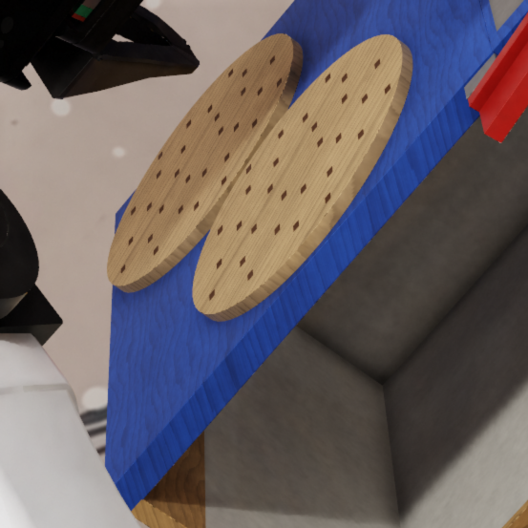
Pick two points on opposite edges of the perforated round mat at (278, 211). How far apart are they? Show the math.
Physical span ≈ 12.1 cm
Edges: (205, 314), (400, 41)
Span in pixels = √((400 − 205)² + (314 − 41)²) = 335 px
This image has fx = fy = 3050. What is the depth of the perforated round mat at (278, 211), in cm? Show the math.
Distance from the camera = focal length × physical span ÷ span in pixels = 3050 × 12.1 ÷ 335 = 110.2 cm
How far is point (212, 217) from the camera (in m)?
1.169
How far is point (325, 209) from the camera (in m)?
1.053
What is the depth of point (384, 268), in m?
1.315
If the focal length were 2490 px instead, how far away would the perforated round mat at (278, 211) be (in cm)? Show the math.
Distance from the camera = focal length × physical span ÷ span in pixels = 2490 × 12.1 ÷ 335 = 89.9 cm
